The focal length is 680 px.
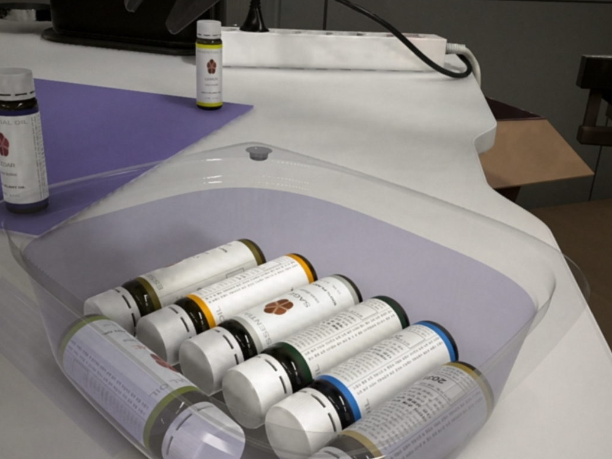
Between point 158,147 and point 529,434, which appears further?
point 158,147

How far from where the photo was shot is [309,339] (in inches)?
9.50

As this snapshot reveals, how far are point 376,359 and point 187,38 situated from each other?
2.459 feet

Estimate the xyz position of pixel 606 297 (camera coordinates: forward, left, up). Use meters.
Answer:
(1.933, -0.857, -0.193)

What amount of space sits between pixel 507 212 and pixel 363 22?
1.653 metres

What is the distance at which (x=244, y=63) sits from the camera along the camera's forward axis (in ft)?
2.772

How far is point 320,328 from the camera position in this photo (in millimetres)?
248

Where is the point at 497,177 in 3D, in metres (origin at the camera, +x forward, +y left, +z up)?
(1.465, -0.414, 0.113)

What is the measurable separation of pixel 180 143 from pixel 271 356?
329 mm

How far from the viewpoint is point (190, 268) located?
285 millimetres

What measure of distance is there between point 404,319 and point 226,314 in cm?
6.9

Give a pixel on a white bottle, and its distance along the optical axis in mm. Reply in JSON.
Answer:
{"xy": [26, 150], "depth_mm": 372}

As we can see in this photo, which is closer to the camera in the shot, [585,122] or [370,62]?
[585,122]

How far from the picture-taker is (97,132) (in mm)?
544

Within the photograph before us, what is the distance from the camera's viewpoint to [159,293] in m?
0.272

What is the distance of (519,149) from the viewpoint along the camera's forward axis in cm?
155.6

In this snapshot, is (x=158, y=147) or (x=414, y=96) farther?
(x=414, y=96)

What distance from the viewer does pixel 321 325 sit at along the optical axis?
0.251m
